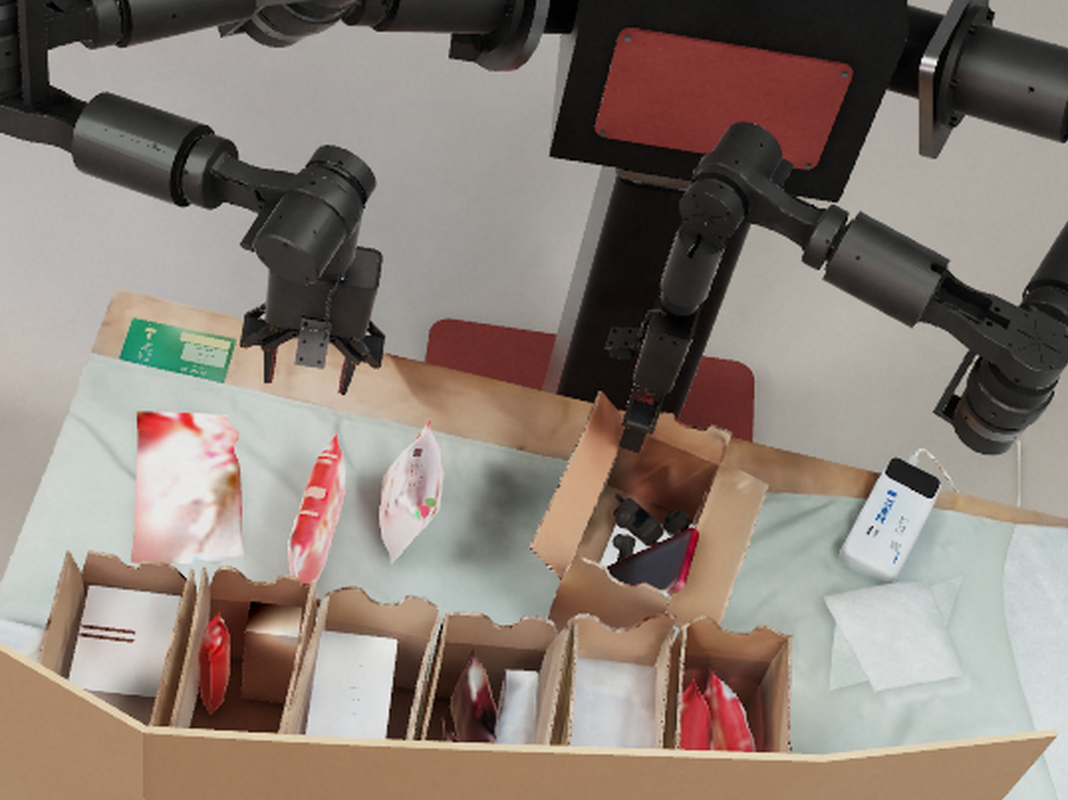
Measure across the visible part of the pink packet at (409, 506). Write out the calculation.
Physical span ≈ 12.8 cm
Opposite edges: (404, 549), (419, 432)
Span in the image = sqrt((419 - 404)^2 + (549 - 432)^2) = 118 px
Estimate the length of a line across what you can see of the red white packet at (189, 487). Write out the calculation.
Physical span ≈ 11.0 cm
Opposite edges: (134, 487), (241, 487)
Span in the image = 241 - 134 = 107 px
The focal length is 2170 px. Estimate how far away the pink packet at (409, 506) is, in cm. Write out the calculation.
Depth = focal length * physical span / span in the image = 2170 * 12.8 / 118 = 235.4 cm
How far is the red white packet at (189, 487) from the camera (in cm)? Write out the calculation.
Depth = focal length * physical span / span in the image = 2170 * 11.0 / 107 = 223.1 cm
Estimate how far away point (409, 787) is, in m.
1.818
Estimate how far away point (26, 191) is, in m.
3.102
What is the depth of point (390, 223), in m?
3.194
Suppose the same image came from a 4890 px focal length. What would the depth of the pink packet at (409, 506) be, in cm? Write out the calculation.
Depth = focal length * physical span / span in the image = 4890 * 12.8 / 118 = 530.4 cm
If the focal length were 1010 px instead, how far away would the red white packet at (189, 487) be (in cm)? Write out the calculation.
Depth = focal length * physical span / span in the image = 1010 * 11.0 / 107 = 103.8 cm
